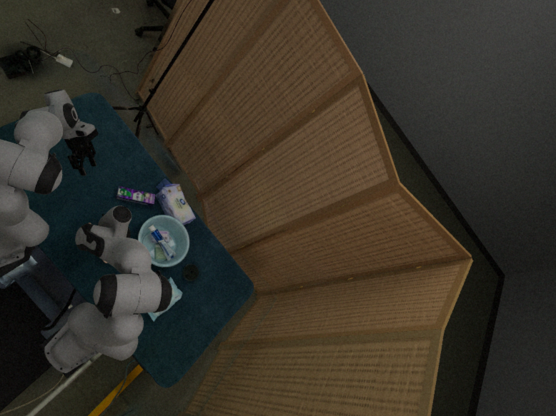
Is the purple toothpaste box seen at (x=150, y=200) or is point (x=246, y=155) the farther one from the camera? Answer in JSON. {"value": "point (x=246, y=155)"}
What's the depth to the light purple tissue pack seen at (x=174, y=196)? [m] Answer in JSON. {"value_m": 1.86}
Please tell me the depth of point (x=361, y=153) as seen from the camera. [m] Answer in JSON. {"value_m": 1.68}
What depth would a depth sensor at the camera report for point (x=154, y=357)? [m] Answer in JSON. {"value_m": 1.65}
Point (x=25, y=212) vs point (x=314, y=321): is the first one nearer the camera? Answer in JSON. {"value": true}
